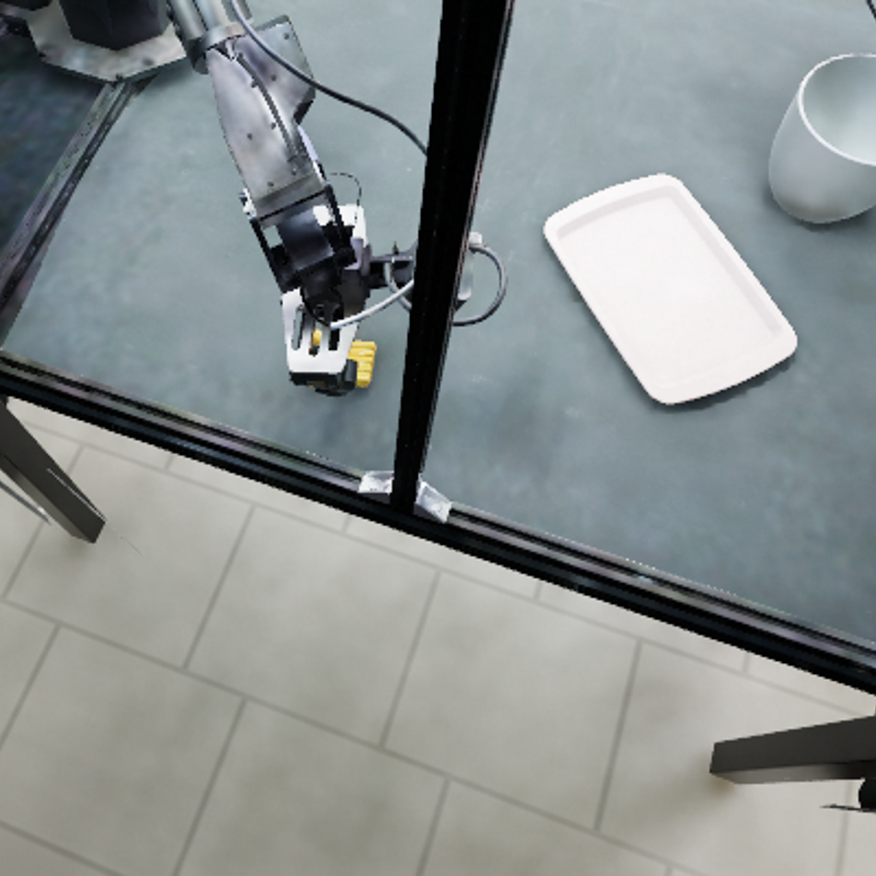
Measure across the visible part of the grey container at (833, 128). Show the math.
True size ≈ 12.9 cm
Opposite edges: (808, 74), (873, 205)
Size in the image = √((873 - 808)² + (205 - 74)²) = 146 px
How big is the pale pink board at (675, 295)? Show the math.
True size ≈ 22.5 cm
Opposite edges: (606, 190), (735, 385)
Size in the image = √((735 - 606)² + (385 - 190)²) = 234 px
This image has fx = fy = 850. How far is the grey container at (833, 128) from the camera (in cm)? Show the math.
Depth = focal length · true size / size in the image = 850 · 12.9 / 146 = 75.1 cm
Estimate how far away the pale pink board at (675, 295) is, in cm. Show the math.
Depth = focal length · true size / size in the image = 850 · 22.5 / 234 = 81.7 cm
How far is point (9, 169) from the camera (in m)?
0.880
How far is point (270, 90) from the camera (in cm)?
53.3
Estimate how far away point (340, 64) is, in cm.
91.7
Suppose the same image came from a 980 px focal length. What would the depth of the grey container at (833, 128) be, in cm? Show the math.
Depth = focal length · true size / size in the image = 980 · 12.9 / 146 = 86.6 cm
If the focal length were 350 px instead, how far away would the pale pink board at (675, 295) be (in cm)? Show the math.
Depth = focal length · true size / size in the image = 350 · 22.5 / 234 = 33.7 cm
